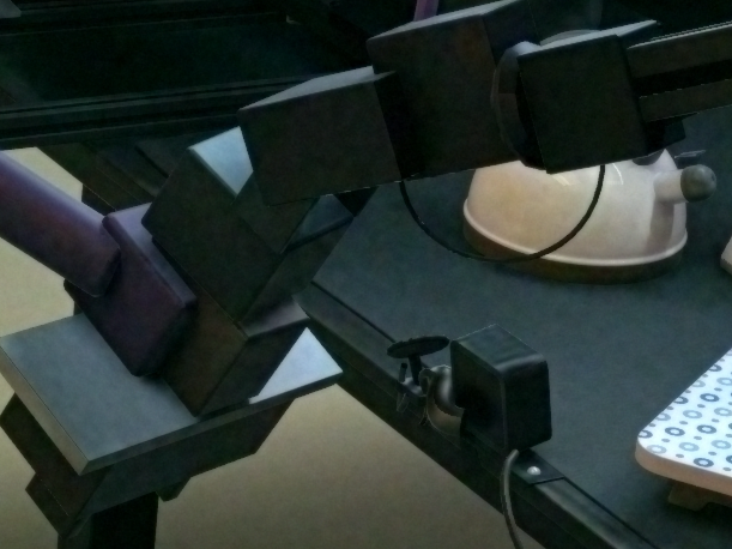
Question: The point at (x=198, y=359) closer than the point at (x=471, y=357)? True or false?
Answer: True.

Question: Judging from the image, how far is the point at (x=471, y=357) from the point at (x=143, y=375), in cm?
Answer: Approximately 41.5 cm.

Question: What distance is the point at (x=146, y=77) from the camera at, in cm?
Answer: Approximately 178.5 cm.

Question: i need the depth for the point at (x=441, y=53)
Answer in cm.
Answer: Approximately 83.9 cm.

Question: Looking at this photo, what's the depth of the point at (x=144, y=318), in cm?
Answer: Approximately 92.0 cm.

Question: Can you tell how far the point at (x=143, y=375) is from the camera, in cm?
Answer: Approximately 93.2 cm.

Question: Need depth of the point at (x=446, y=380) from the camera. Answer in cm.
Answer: Approximately 135.6 cm.

